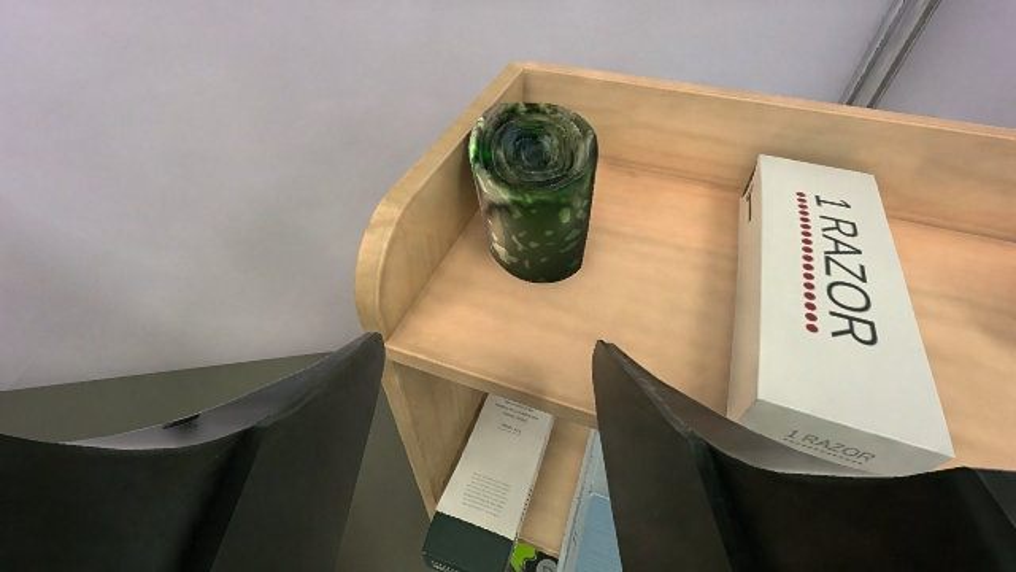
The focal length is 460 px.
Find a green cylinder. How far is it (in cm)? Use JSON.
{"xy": [535, 172], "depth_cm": 22.2}
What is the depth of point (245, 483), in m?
0.071
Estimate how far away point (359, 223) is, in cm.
55.9
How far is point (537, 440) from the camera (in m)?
0.364
